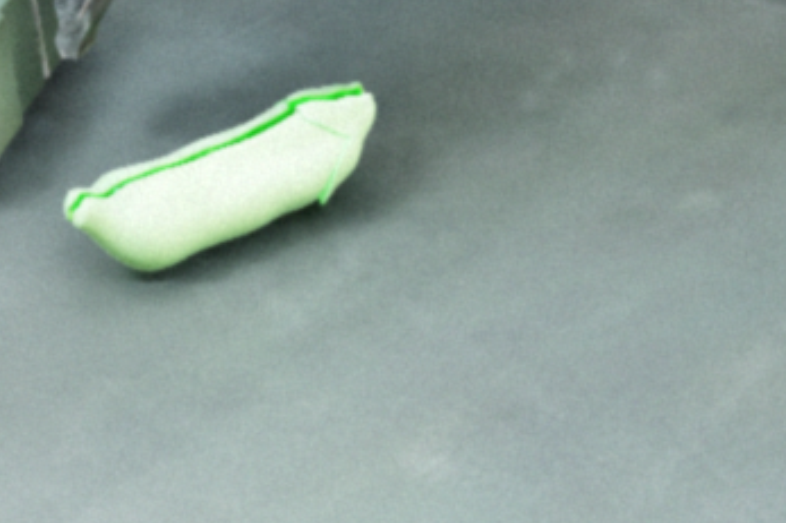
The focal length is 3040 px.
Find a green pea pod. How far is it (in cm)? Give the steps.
Position in the image: (214, 202)
Edge pixels: (99, 245), (371, 127)
Size in pixels = sqrt((371 - 99)^2 + (245 - 127)^2) = 296 px
Real size ≈ 8.2 cm
Distance = focal length * real size / size in pixels = 3040 * 8.2 / 296 = 84.2 cm
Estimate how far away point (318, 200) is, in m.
0.837
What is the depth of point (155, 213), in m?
0.800
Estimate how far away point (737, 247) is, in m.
0.796
